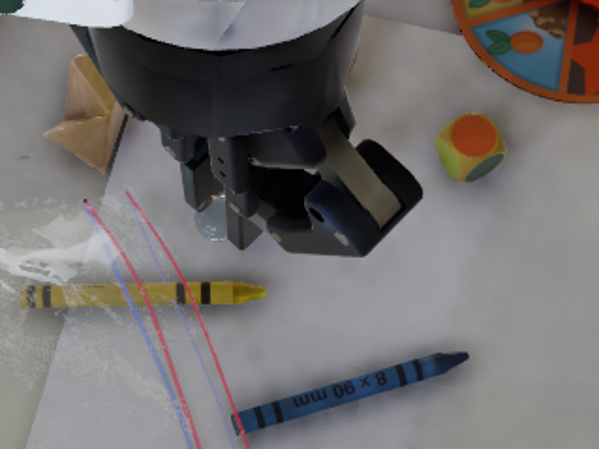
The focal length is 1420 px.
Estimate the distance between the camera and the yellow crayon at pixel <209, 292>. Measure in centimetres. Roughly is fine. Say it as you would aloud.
fifty centimetres
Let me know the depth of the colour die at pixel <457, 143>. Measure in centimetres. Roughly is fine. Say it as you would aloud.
fifty-one centimetres
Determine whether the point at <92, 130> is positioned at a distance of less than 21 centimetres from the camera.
no
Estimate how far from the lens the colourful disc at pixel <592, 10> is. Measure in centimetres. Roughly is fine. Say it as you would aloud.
fifty-six centimetres
